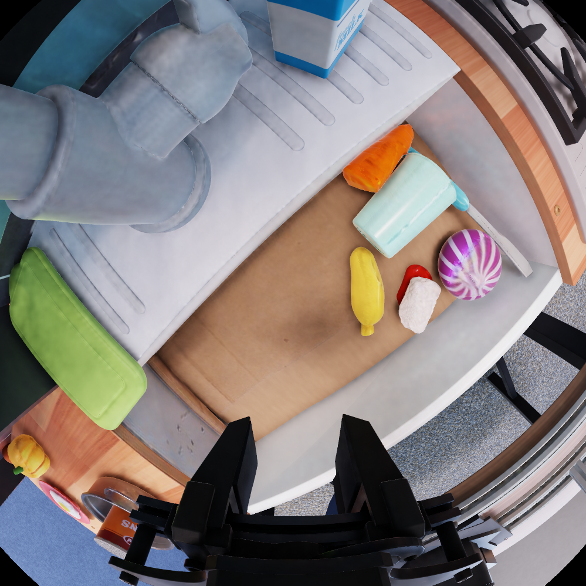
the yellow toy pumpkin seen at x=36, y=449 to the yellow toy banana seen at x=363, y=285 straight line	37 centimetres.
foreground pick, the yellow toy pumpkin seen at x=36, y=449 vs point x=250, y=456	Point x=250, y=456.
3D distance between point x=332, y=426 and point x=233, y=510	16 centimetres.
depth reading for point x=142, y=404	19 centimetres.
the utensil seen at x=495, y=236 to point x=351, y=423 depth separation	7 centimetres.
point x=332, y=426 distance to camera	20 centimetres.
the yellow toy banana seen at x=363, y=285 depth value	18 centimetres.
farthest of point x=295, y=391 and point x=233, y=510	Point x=295, y=391.
